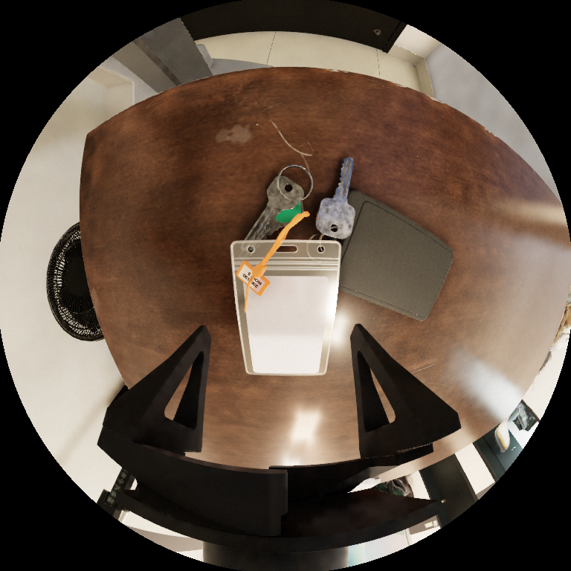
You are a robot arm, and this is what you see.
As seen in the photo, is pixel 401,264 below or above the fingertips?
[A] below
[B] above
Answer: [B] above
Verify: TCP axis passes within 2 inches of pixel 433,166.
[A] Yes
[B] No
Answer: [B] No
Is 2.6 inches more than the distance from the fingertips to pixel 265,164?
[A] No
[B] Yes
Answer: [A] No
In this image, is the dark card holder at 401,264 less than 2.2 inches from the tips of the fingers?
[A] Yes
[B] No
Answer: [B] No
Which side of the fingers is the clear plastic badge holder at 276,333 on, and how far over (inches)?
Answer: left by 0.1 inches
